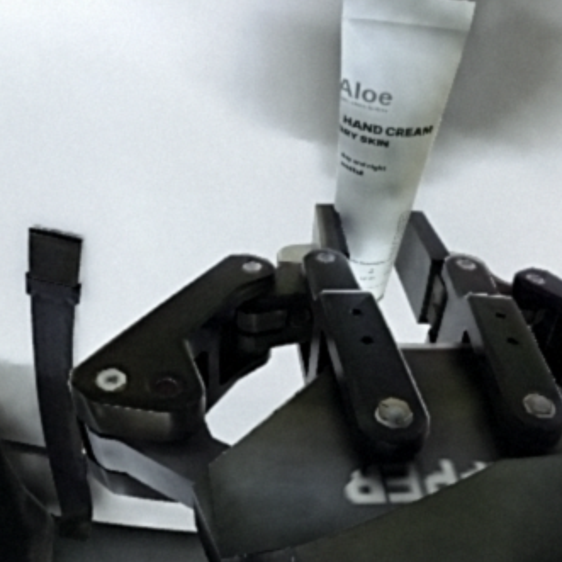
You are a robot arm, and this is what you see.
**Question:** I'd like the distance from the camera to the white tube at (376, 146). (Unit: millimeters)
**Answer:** I'd say 136 millimeters.

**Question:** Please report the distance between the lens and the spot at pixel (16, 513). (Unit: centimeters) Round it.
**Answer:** The spot at pixel (16, 513) sits about 32 centimeters away.

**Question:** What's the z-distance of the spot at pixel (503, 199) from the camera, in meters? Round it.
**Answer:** Its depth is about 0.21 meters.

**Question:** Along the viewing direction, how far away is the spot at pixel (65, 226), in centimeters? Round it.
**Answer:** Around 21 centimeters.

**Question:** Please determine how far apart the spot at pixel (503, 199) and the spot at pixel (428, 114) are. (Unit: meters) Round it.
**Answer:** The distance is about 0.10 meters.

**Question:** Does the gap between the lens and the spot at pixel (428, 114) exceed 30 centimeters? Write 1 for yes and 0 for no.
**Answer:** 0

